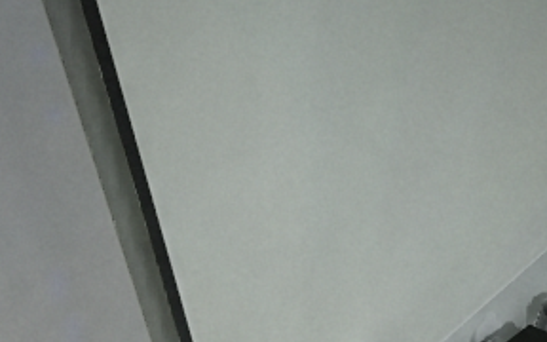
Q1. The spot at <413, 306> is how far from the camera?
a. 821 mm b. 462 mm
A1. b. 462 mm

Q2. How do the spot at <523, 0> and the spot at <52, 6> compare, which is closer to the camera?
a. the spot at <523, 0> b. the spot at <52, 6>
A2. b. the spot at <52, 6>

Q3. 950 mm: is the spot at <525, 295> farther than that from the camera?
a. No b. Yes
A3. b. Yes

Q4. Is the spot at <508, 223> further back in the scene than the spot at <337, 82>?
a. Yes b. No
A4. a. Yes

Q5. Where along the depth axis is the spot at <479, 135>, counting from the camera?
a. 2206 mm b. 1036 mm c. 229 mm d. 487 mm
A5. d. 487 mm

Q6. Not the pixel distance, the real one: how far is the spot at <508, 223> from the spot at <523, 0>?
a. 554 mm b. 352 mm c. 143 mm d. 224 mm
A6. d. 224 mm

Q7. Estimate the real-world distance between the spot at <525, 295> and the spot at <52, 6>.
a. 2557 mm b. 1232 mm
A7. b. 1232 mm

